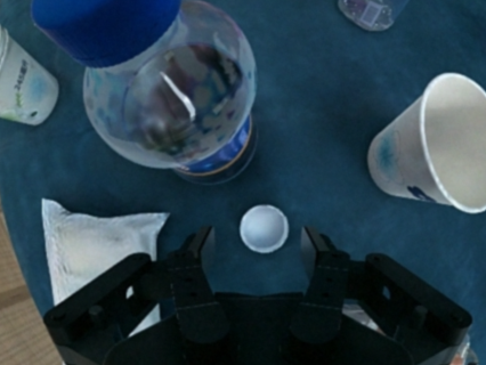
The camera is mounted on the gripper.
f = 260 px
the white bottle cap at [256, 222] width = 3 cm.
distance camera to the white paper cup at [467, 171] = 13 cm.
